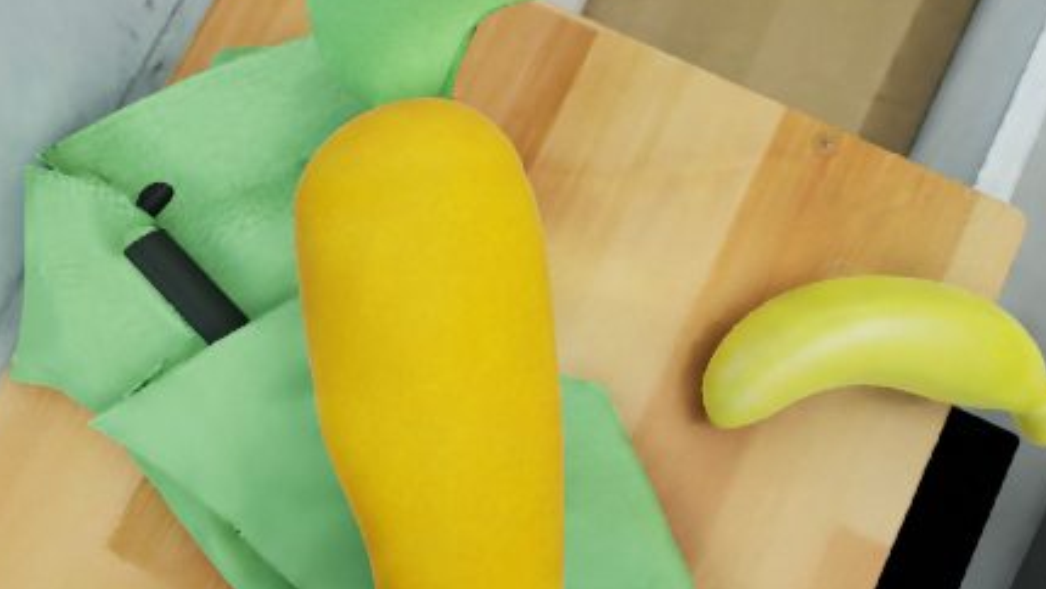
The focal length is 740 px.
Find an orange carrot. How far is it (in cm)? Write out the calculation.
Position in the image: (392, 378)
Edge pixels: (314, 382), (559, 375)
Size in pixels = sqrt((559 - 314)^2 + (382 - 375)^2) = 245 px
Physical size ≈ 3.5 cm
Depth = focal length * physical size / size in pixels = 740 * 3.5 / 245 = 10.6 cm
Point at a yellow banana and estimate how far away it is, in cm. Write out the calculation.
Position in the image: (859, 322)
Edge pixels: (718, 347), (1045, 364)
Size in pixels = sqrt((1045 - 718)^2 + (364 - 347)^2) = 327 px
Physical size ≈ 7.8 cm
Depth = focal length * physical size / size in pixels = 740 * 7.8 / 327 = 17.7 cm
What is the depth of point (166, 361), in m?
0.191
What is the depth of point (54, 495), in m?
0.208
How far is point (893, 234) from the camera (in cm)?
21.2
